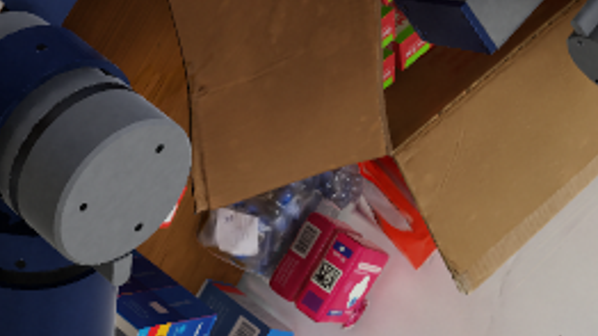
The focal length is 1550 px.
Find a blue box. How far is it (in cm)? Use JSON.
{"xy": [261, 332], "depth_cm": 163.1}
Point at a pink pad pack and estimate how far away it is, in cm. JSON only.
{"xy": [318, 241], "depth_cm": 160.1}
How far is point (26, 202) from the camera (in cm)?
66.8
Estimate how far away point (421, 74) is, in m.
1.351
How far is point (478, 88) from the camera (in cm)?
134.7
